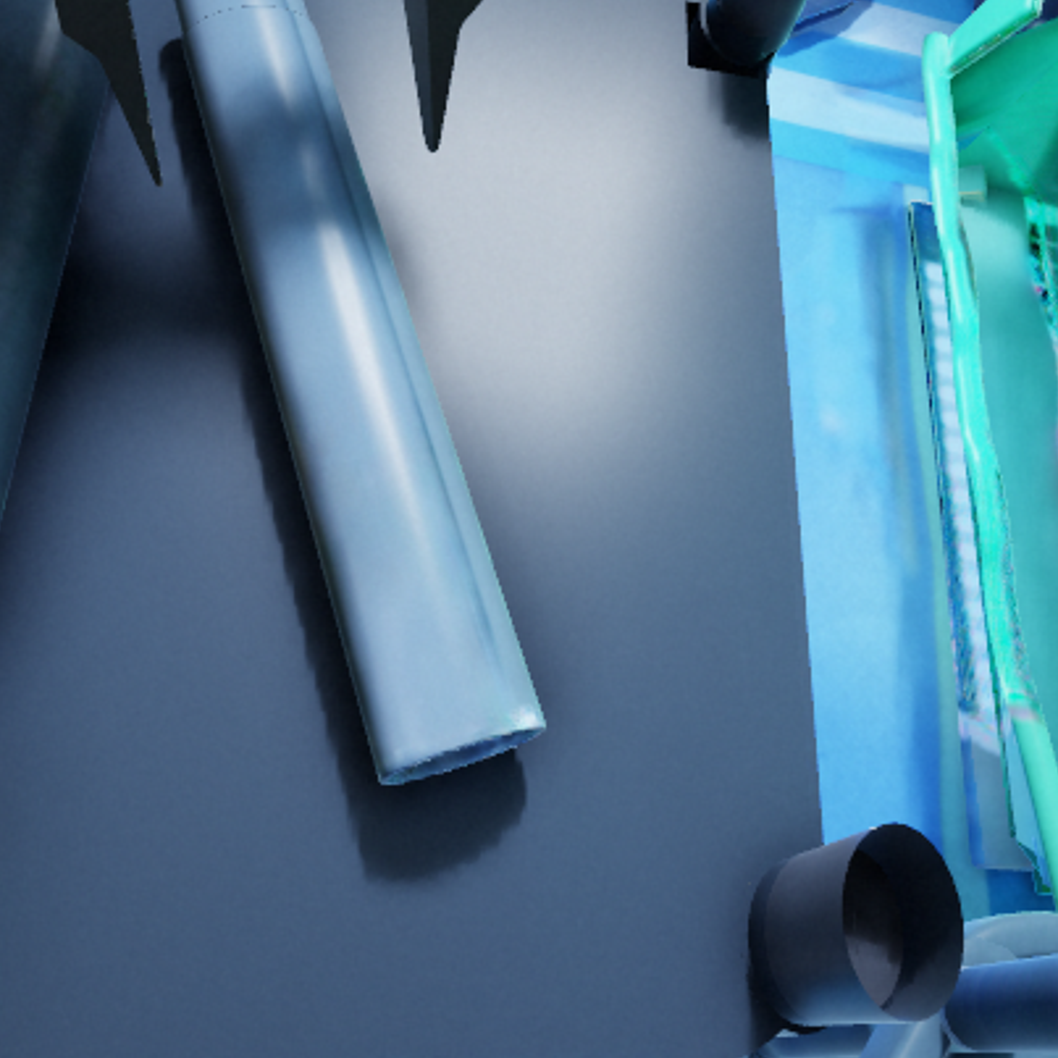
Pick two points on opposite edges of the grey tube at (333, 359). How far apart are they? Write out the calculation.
Physical span ≈ 3.2 cm
Edges: (270, 377), (416, 337)
Span in pixels = √((416 - 270)² + (377 - 337)²) = 151 px
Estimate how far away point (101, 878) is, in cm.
21.7
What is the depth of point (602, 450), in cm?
28.2
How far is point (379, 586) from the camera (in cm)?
23.0
